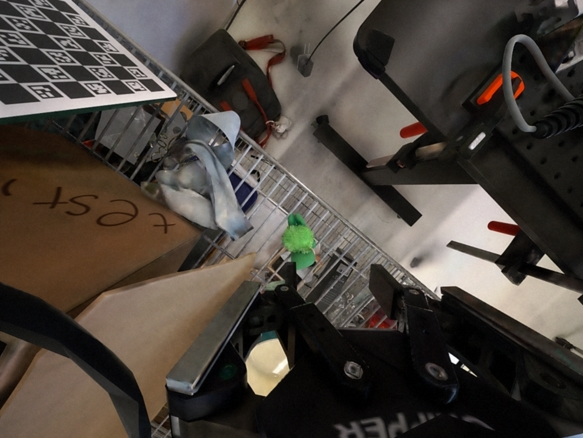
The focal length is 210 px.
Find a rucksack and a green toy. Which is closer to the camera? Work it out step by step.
Rucksack: pixel (225, 73), depth ≈ 76.4 cm
Green toy: pixel (300, 247), depth ≈ 27.6 cm
Comparison: 27.6 < 76.4
Closer to the camera: green toy
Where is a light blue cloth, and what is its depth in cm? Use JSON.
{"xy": [218, 187], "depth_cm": 26.5}
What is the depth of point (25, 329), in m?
0.036
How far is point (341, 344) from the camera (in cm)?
7.3
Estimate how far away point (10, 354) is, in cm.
9.4
